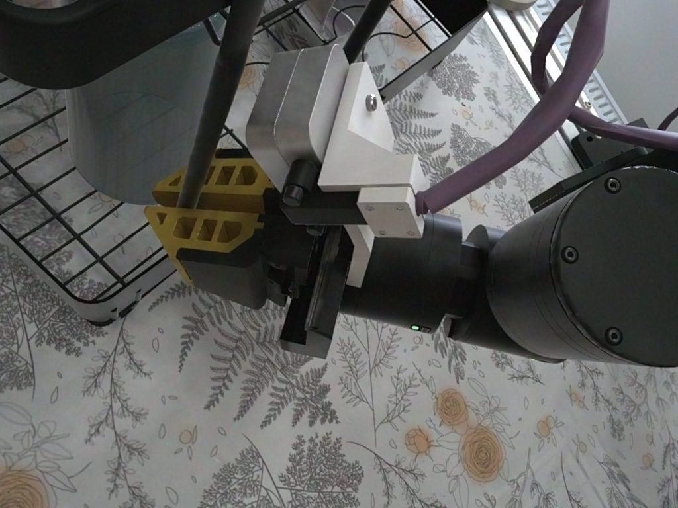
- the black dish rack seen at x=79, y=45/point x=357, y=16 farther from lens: point x=357, y=16
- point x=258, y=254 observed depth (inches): 8
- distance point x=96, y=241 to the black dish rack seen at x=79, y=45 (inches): 10
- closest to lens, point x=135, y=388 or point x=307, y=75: point x=307, y=75
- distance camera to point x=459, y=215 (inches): 17
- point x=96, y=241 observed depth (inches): 12
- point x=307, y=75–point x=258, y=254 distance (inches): 3
